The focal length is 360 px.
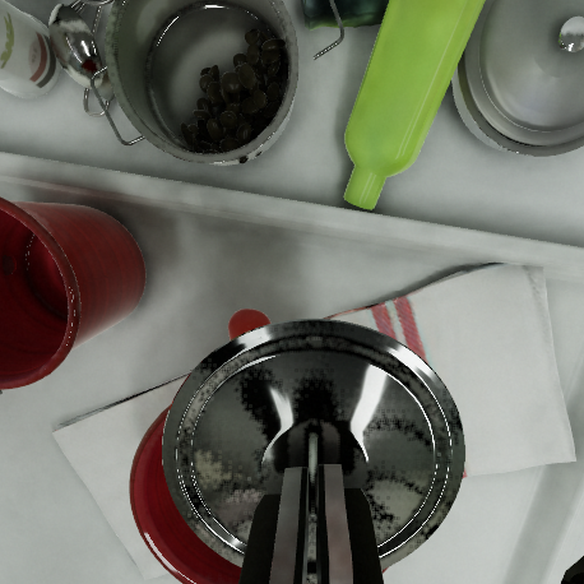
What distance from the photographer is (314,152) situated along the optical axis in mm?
225

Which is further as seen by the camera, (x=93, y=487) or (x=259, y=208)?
(x=93, y=487)

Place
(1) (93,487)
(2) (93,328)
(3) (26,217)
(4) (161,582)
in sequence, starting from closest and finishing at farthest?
(3) (26,217) → (2) (93,328) → (1) (93,487) → (4) (161,582)

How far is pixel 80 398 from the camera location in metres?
0.27

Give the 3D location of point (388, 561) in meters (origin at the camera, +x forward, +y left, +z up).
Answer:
(0.121, -0.034, -0.094)

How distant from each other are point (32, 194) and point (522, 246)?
0.29 meters

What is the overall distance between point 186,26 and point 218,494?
0.792 feet

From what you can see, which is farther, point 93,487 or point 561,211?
point 93,487

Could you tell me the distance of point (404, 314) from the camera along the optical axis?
0.23 m

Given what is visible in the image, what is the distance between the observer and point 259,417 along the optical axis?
0.11 m

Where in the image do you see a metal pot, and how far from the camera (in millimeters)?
(200, 1), 210 millimeters

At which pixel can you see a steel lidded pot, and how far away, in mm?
(460, 80), 186 mm

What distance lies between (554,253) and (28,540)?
430 mm

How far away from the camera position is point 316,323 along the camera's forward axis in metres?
0.10

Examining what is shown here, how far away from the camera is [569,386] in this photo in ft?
0.78

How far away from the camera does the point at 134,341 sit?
0.25m

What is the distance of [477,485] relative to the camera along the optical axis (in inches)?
10.24

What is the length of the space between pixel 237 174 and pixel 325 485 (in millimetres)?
191

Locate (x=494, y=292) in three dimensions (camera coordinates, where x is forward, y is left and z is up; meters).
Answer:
(0.216, -0.127, -0.001)
